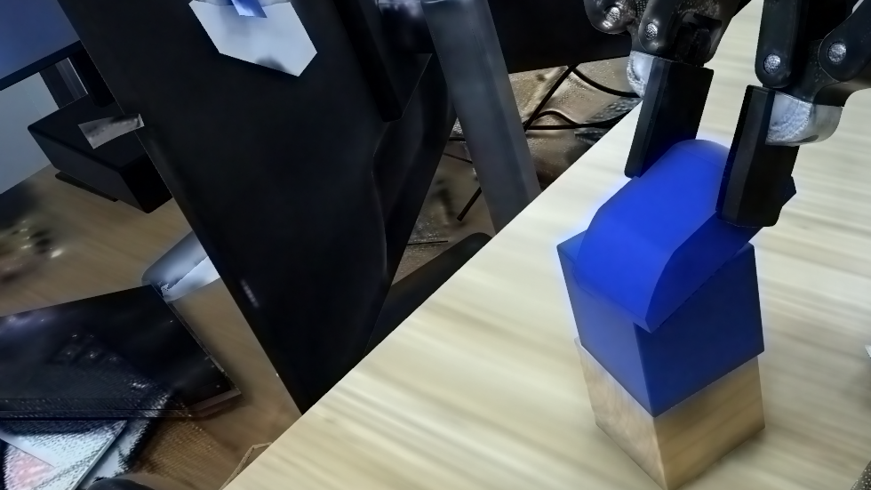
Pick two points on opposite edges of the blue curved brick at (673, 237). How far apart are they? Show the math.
True size ≈ 3.8 cm
Edges: (623, 185), (711, 276)
Size in the image = √((711 − 623)² + (276 − 185)²) = 127 px
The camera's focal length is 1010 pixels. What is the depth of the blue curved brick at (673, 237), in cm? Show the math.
Depth = focal length × true size ÷ size in the image = 1010 × 3.8 ÷ 127 = 30.2 cm
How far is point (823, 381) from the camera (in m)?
0.43
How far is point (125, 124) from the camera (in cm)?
51.1
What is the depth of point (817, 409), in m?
0.41
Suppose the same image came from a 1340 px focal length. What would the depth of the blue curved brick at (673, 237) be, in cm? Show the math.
Depth = focal length × true size ÷ size in the image = 1340 × 3.8 ÷ 127 = 40.1 cm
